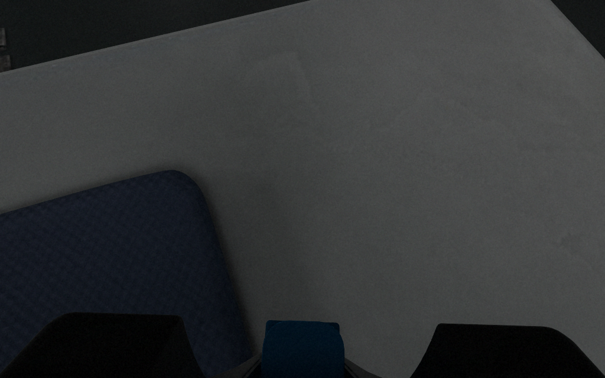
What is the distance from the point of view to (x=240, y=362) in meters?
0.183

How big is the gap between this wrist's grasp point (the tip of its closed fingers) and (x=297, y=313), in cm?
6.4

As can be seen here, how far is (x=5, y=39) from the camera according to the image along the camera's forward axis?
1.213 m

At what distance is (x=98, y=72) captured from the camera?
277mm

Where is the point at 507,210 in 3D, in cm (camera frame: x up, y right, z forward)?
(-1.6, 15.6, 25.0)

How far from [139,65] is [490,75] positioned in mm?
313

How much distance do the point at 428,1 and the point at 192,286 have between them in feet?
1.129

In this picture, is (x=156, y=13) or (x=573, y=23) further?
(x=573, y=23)

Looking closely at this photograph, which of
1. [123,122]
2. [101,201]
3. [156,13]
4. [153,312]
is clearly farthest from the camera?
[156,13]

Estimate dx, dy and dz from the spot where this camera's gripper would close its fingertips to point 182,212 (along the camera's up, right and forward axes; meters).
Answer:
(0.064, -0.075, 0.062)

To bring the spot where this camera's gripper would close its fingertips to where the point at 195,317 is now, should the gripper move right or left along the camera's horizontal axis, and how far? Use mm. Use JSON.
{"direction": "left", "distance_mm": 60}

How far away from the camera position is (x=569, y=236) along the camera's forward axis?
0.245 meters

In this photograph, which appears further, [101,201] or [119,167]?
[119,167]

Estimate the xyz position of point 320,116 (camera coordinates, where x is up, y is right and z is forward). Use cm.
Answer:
(6.0, 1.5, 27.3)

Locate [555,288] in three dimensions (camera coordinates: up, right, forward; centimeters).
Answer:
(-7.0, 17.7, 22.9)

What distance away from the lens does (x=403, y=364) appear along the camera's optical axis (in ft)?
0.675

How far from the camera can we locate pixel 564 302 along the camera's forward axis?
8.89 inches

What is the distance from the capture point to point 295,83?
0.284 metres

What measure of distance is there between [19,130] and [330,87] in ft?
0.817

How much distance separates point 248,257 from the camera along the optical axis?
8.88 inches

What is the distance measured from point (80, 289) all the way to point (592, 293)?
336 mm

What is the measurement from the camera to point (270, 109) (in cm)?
27.3

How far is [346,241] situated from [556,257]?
0.154m

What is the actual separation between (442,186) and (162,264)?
0.207 meters

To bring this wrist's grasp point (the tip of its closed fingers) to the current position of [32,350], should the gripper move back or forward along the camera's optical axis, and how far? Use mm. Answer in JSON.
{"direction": "back", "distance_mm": 106}

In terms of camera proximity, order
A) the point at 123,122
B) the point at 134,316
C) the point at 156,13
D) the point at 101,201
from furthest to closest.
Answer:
the point at 156,13
the point at 123,122
the point at 101,201
the point at 134,316

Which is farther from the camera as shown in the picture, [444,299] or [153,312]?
[444,299]
